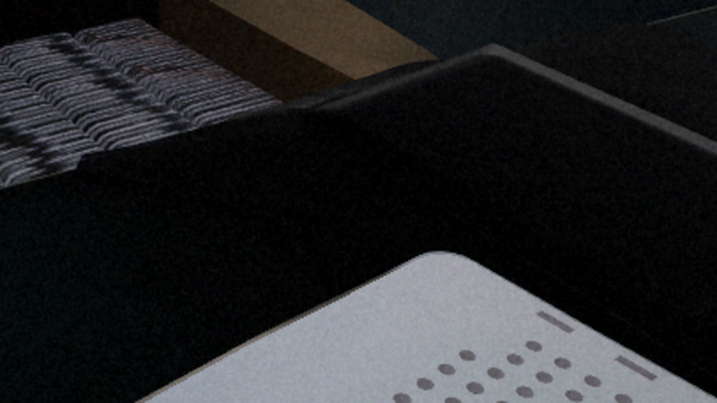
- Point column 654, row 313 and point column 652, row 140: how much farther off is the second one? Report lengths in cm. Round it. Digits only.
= 12
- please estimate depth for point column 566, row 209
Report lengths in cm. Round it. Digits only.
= 37
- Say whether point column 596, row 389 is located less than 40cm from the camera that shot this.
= Yes
